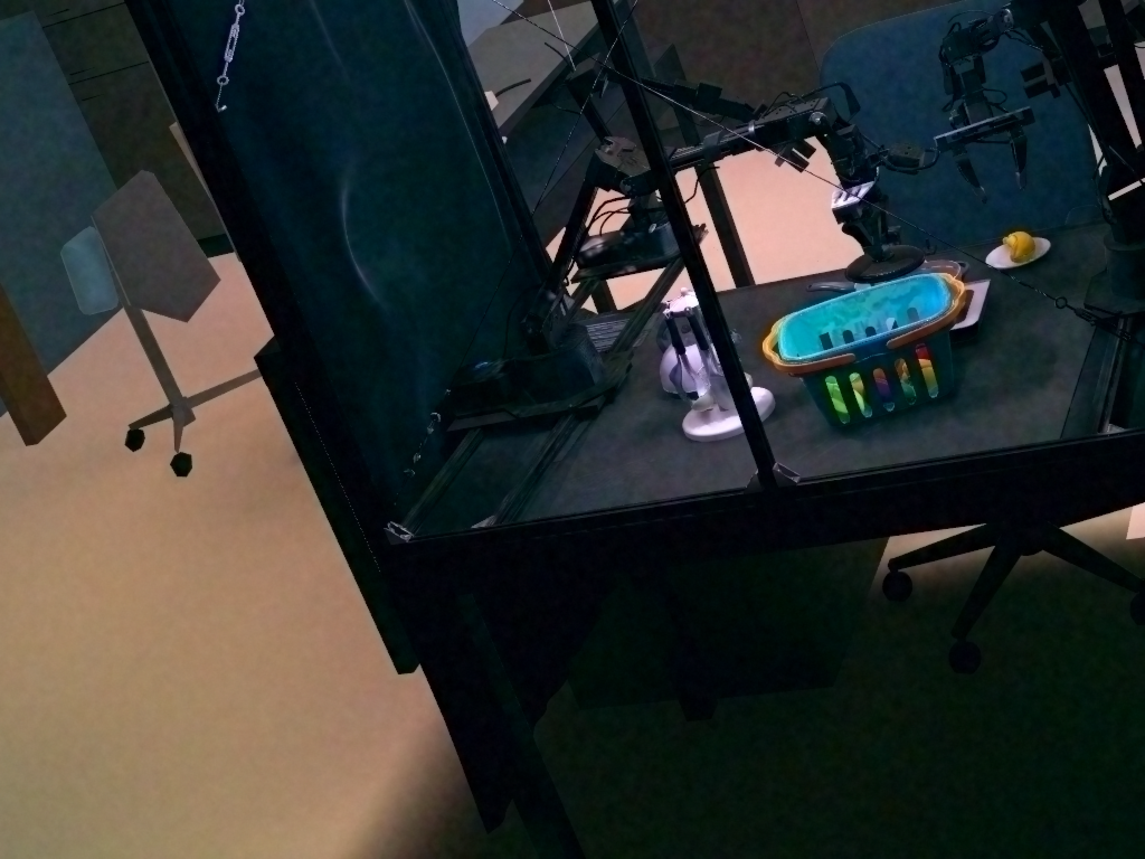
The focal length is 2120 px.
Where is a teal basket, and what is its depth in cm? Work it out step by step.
Location: (926, 291)
Edges: (855, 290), (892, 412)
Size in pixels = sqrt((892 - 855)^2 + (412 - 290)^2) = 127 px
Actual size ≈ 18.9 cm
Depth = focal length * actual size / size in pixels = 2120 * 18.9 / 127 = 315.5 cm
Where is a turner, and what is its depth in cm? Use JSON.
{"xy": [719, 387], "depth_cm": 304.4}
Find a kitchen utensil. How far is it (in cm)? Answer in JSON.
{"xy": [707, 402], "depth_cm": 304.6}
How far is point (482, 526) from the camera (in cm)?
301.4
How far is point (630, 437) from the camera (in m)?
3.157
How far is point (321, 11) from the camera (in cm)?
319.7
